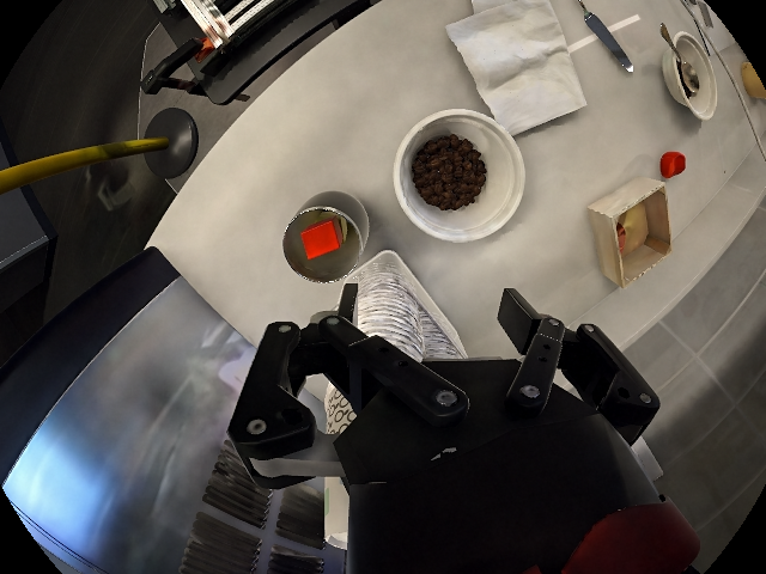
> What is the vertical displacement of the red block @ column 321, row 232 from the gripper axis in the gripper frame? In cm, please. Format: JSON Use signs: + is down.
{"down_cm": -0.7}
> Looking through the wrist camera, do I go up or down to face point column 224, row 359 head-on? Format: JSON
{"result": "down"}
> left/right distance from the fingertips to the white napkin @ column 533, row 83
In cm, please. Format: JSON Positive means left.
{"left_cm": -16.1}
